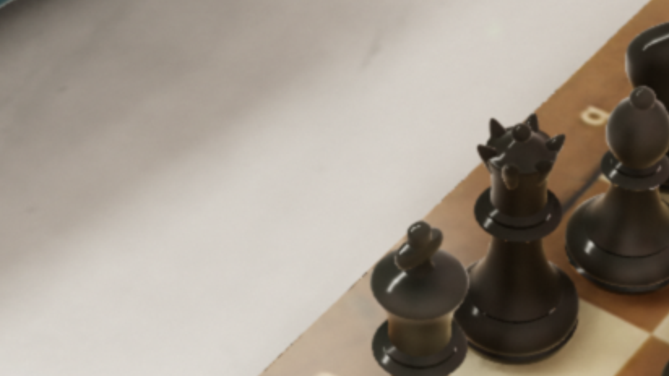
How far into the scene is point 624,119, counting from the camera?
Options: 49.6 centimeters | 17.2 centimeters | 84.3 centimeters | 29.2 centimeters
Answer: 29.2 centimeters
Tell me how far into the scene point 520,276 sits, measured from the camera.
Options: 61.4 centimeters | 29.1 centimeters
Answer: 29.1 centimeters
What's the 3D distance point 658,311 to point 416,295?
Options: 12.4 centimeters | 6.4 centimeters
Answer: 6.4 centimeters
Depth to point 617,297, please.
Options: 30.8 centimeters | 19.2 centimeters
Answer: 30.8 centimeters
